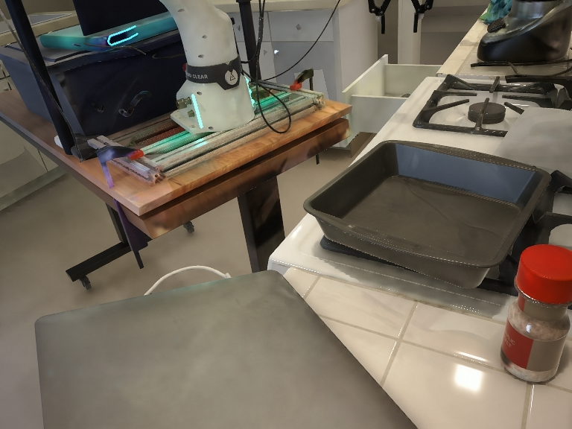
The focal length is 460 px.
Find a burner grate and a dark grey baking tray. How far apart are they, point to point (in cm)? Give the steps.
Burner grate: at (547, 92), depth ≈ 94.7 cm
Dark grey baking tray: at (421, 204), depth ≈ 58.7 cm
Gap in the image plane ≈ 43.6 cm
Depth gap = 94.7 − 58.7 = 36.0 cm
Straight-line distance = √(gap in the image plane² + depth gap²) = √(43.6² + 36.0²) = 56.5 cm
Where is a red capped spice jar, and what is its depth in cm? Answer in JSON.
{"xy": [534, 335], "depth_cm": 35.8}
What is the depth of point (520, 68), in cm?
105.9
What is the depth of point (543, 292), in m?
0.336
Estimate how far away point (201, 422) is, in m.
0.331
